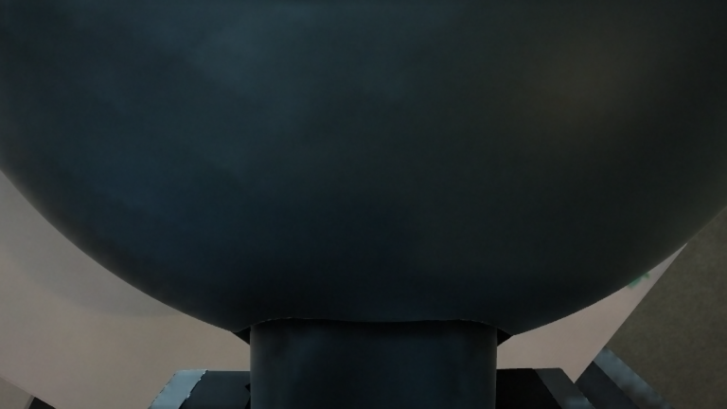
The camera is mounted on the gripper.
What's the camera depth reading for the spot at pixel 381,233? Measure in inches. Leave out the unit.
1.8
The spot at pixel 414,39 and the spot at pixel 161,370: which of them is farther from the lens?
spot at pixel 161,370
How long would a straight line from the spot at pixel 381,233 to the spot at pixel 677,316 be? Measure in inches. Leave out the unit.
50.3
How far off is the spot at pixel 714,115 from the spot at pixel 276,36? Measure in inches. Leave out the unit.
1.6
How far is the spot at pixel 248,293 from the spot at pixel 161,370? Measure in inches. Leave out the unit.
12.2
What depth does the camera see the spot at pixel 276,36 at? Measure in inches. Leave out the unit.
1.6
